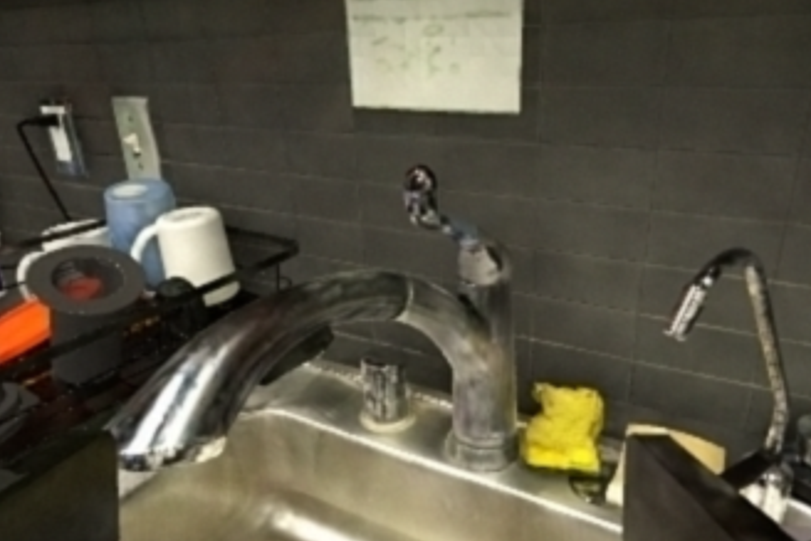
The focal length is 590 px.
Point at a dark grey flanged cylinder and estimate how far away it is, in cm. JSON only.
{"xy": [82, 285], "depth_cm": 49.6}
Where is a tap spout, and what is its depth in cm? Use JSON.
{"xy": [468, 332], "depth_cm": 42.2}
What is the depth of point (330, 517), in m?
0.58
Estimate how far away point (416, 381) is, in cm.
60.5
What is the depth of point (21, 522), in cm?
7.5
